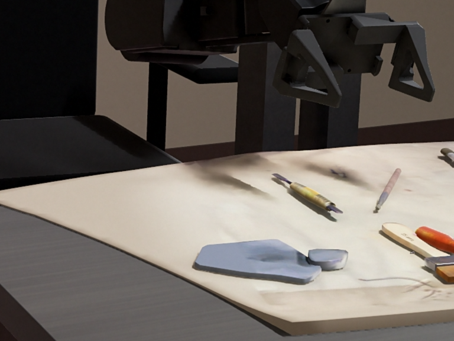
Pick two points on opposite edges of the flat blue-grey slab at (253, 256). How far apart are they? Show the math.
Real size ≈ 11.8 cm
Edge pixels: (200, 250), (343, 267)
Apparent size = √((343 - 200)² + (267 - 250)²) = 144 px
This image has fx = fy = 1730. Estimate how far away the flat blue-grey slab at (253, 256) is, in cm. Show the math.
Depth = focal length × real size / apparent size = 1730 × 11.8 / 144 = 141.8 cm
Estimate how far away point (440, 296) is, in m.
1.34
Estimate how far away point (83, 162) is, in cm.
278.5
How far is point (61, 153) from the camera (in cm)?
283.9
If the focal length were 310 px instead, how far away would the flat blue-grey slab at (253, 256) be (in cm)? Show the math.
Depth = focal length × real size / apparent size = 310 × 11.8 / 144 = 25.4 cm
